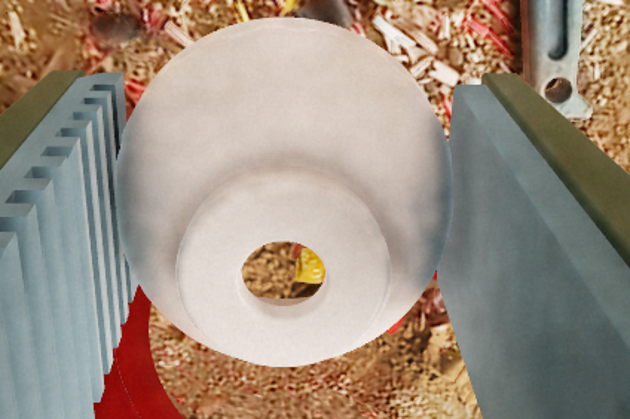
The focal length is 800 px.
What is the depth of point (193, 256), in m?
0.066
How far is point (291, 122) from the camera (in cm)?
6.7
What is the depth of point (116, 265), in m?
0.079
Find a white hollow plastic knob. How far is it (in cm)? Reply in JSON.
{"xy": [306, 159], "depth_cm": 6.7}
